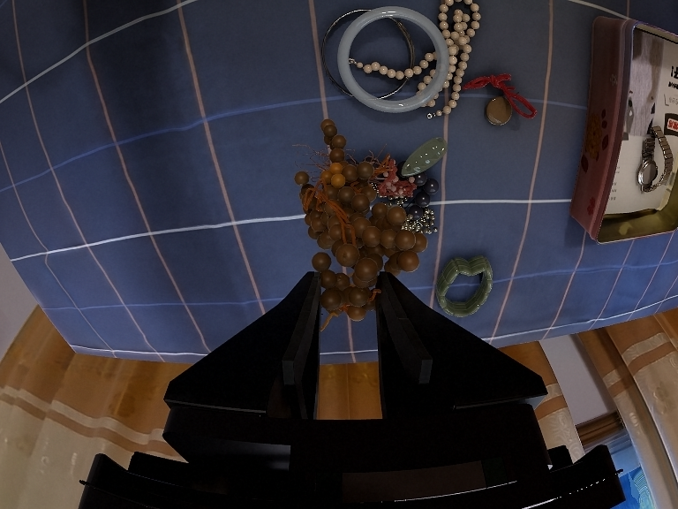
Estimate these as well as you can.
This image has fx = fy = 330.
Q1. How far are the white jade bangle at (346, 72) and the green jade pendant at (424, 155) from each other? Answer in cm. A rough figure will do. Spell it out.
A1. Nine centimetres

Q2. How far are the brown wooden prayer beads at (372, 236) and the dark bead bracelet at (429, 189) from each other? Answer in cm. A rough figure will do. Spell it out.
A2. Fifteen centimetres

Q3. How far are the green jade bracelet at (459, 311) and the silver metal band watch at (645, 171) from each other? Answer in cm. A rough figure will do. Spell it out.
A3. Twenty-six centimetres

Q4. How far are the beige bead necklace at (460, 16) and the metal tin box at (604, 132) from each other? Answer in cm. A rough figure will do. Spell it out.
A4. Fifteen centimetres

